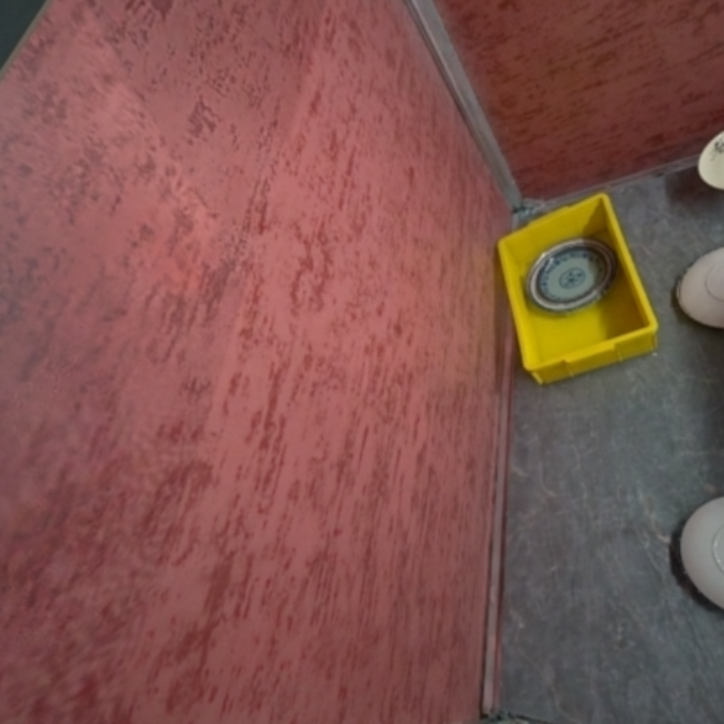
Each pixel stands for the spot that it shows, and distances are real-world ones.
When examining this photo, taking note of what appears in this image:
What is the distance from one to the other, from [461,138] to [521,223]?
290 millimetres

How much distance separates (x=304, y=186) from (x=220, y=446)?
32.3 cm

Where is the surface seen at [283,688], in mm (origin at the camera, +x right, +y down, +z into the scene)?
(-79, 327, 469)

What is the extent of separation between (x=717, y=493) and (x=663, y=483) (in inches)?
3.11

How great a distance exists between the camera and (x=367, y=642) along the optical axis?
23.03 inches

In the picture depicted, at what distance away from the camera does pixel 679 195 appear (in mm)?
1040

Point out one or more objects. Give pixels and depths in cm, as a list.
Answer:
- blue patterned plate (572, 265): 108.6 cm
- yellow plastic bin (565, 342): 102.6 cm

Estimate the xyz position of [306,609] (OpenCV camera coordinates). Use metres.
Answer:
(-0.059, 0.266, 0.507)

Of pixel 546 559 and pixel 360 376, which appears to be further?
pixel 546 559

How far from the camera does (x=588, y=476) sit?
878 mm

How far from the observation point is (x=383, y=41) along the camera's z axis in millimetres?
830

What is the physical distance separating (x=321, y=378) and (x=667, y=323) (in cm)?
74.1

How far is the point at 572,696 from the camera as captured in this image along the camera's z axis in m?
0.73

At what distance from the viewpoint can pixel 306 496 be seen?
526 mm

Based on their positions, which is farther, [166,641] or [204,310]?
[204,310]

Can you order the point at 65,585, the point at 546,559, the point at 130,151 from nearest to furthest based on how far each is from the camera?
the point at 65,585 → the point at 130,151 → the point at 546,559

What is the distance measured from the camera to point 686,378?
2.820ft

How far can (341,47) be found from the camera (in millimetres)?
711
